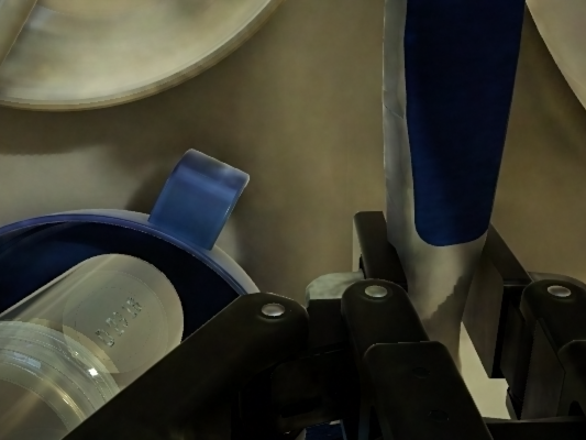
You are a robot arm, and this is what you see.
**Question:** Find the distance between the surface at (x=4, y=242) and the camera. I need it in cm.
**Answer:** It's about 20.1 cm away.

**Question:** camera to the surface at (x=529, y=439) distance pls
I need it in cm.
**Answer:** The surface at (x=529, y=439) sits about 9.5 cm away.

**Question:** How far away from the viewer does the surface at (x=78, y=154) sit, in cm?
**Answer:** The surface at (x=78, y=154) sits about 22.4 cm away.

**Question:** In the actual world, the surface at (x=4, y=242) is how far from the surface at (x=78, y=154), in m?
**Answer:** Somewhere around 0.038 m.

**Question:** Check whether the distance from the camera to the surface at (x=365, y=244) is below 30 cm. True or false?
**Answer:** true

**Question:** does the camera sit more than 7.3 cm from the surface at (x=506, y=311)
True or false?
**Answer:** true

